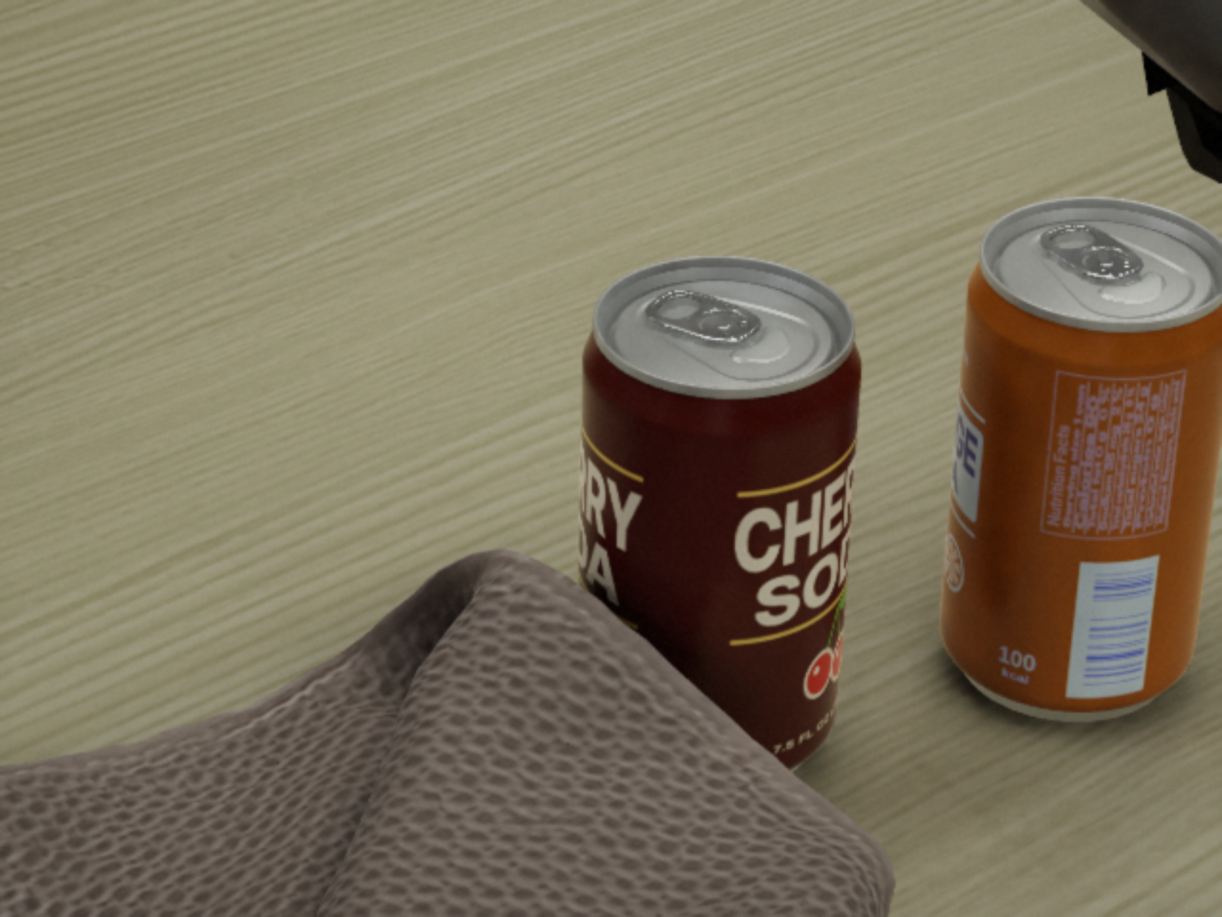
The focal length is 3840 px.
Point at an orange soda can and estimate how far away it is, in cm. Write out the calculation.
Position in the image: (1022, 602)
Edge pixels: (1063, 721), (1108, 196)
Apparent size = sqrt((1108 - 1063)**2 + (721 - 196)**2) = 527 px
Actual size ~ 11.5 cm
Depth = focal length * actual size / apparent size = 3840 * 11.5 / 527 = 83.8 cm
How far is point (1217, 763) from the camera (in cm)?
83.9
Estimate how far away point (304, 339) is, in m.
0.981
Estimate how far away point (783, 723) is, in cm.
81.3
